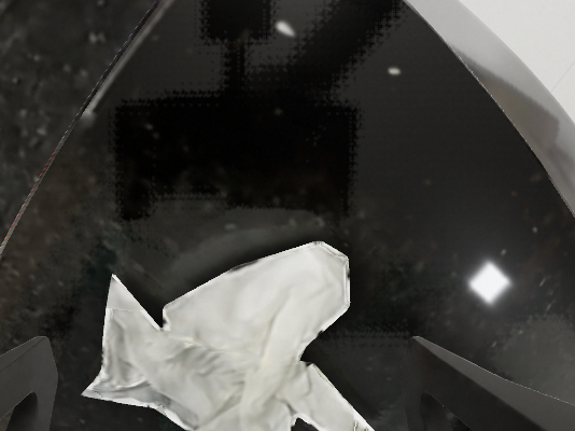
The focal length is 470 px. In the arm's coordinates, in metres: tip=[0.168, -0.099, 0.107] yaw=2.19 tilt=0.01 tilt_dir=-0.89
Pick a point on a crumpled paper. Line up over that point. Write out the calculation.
Crumpled paper: at (257, 339)
Spot straight below the gripper: (229, 316)
Offset right in the picture ≈ 0.008 m
Offset up in the picture ≈ -0.011 m
Picture right, in the arm's axes = (cos(yaw), sin(yaw)) = (cos(2.19), sin(2.19)) = (-0.580, 0.814)
Picture up, in the arm's axes = (-sin(yaw), cos(yaw)) = (-0.814, -0.580)
Move = offset right × picture right + offset up × picture up = 0.008 × (-0.580, 0.814) + (-0.011) × (-0.814, -0.580) = (0.004, 0.013) m
Target = tip + move = (0.168, -0.099) + (0.004, 0.013) = (0.172, -0.086) m
Length of the move = √(0.004² + 0.013²) = 0.014 m
Lined up before moving (within 0.02 m)? 0.014 < 0.02, so yes
